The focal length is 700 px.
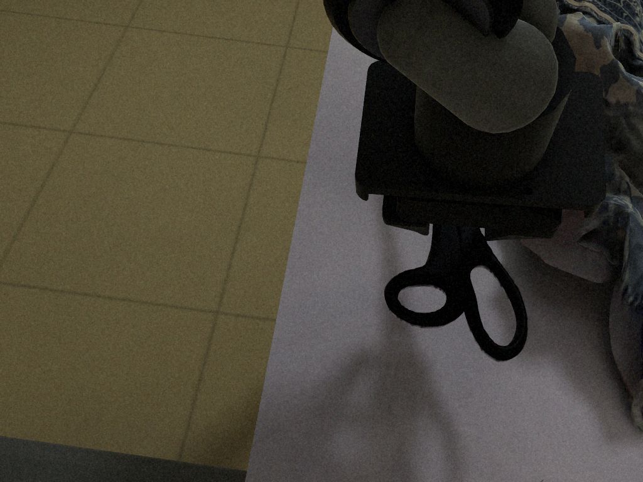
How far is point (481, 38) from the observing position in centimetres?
20.4

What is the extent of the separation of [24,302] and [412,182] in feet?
4.046

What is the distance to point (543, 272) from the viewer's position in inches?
17.75

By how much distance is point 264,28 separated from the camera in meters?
2.000

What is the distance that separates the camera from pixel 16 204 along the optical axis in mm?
1514

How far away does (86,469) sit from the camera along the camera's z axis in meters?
0.949

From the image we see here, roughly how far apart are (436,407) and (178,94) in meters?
1.538

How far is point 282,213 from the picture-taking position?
1.547 m

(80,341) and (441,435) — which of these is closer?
(441,435)

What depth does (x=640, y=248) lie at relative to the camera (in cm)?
38.7

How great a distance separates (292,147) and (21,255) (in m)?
0.653

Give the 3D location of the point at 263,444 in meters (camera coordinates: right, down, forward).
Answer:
(-0.030, 0.105, 0.364)

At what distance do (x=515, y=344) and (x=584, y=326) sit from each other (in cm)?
11.0

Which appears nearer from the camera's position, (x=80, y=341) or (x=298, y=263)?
(x=298, y=263)

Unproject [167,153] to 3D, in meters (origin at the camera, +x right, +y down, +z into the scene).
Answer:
(-0.361, -0.205, 1.646)

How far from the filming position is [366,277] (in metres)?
0.438

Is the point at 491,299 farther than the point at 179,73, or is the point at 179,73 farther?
the point at 179,73
